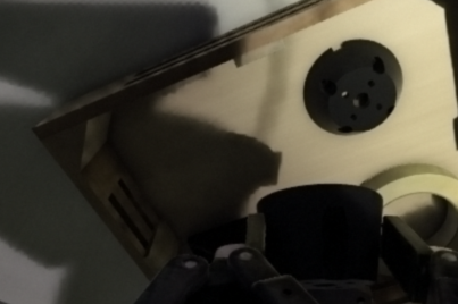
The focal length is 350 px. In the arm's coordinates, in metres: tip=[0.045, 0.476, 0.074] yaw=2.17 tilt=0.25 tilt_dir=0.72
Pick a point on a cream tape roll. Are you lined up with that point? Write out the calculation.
Cream tape roll: pixel (455, 227)
Where the gripper would land: (292, 130)
Error right in the picture ≈ 0.147 m
Error up in the picture ≈ -0.083 m
Picture right, in the arm's axes = (cos(yaw), sin(yaw)) = (cos(2.17), sin(2.17)) = (-0.564, 0.826)
Picture up, in the arm's axes = (-sin(yaw), cos(yaw)) = (-0.826, -0.564)
Move = error right × picture right + error up × picture up = 0.147 × (-0.564, 0.826) + (-0.083) × (-0.826, -0.564) = (-0.014, 0.168) m
Goal = tip + move = (0.045, 0.476) + (-0.014, 0.168) = (0.031, 0.644) m
Distance to move = √((-0.014)² + 0.168²) = 0.169 m
Lined up (within 0.02 m)? 0.169 ≥ 0.02, so no
